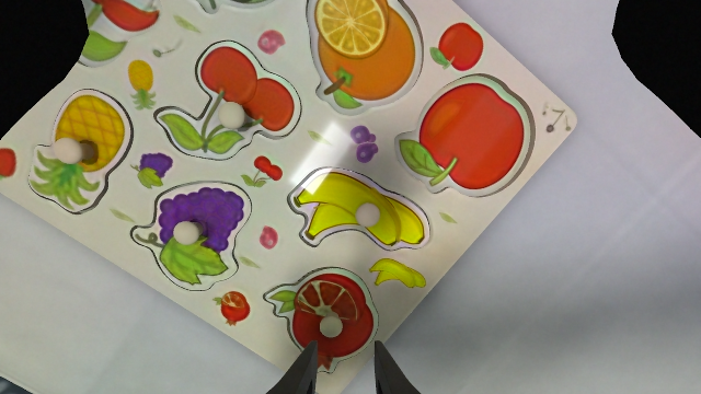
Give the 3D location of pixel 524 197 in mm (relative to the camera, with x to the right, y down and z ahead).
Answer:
(103, 0, 134)

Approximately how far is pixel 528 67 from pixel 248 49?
149 millimetres

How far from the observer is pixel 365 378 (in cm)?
15.5

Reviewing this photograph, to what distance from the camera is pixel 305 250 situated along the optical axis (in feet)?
0.427

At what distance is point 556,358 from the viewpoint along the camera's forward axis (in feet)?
0.504

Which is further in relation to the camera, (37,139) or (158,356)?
(158,356)

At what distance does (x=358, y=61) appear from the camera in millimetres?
118

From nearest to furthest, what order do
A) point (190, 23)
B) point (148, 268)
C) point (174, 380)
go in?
point (190, 23), point (148, 268), point (174, 380)

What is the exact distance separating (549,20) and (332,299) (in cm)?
19.3

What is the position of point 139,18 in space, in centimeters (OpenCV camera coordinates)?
(-10.6, -9.0, 11.3)

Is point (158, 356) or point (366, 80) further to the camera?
point (158, 356)

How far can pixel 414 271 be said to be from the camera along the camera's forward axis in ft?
0.435

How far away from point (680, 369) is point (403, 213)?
0.754 ft

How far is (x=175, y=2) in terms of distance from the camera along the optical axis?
0.358 feet

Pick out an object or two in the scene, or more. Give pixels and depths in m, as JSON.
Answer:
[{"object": "fruit puzzle board", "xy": [472, 129], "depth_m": 0.124}]

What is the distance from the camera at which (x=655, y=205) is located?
13.6 cm

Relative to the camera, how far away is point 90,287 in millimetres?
141

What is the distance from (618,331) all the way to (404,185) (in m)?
0.179
